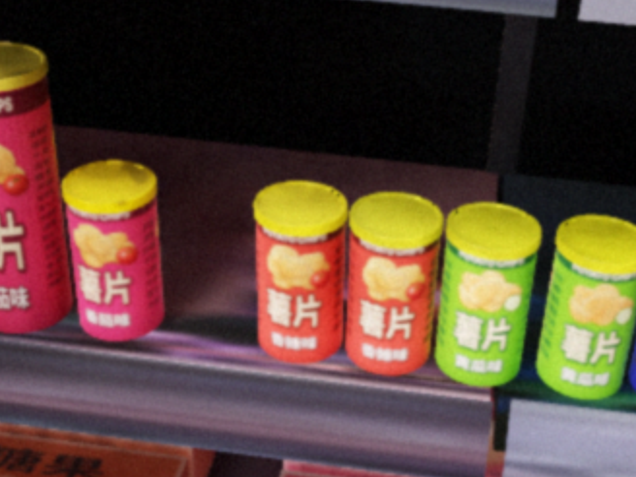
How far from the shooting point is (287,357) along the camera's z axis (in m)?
0.739

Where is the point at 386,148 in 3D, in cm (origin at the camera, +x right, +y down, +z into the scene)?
(7.2, -9.4, 102.5)

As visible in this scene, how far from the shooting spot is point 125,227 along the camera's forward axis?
71.0 cm

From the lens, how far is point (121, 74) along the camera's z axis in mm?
1035

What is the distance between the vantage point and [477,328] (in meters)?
0.697

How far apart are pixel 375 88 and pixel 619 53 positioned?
241 millimetres

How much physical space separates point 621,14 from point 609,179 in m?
0.490

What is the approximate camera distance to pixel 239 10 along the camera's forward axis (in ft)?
3.204

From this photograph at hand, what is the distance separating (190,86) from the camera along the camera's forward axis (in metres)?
1.028

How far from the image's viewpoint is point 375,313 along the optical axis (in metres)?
0.706

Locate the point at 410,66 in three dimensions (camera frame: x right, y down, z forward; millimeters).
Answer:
(92, -171, 975)

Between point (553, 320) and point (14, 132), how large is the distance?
0.397m

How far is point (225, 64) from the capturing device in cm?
100.9

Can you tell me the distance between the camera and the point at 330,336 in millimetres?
739

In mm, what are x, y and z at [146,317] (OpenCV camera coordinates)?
(-129, 59, 759)
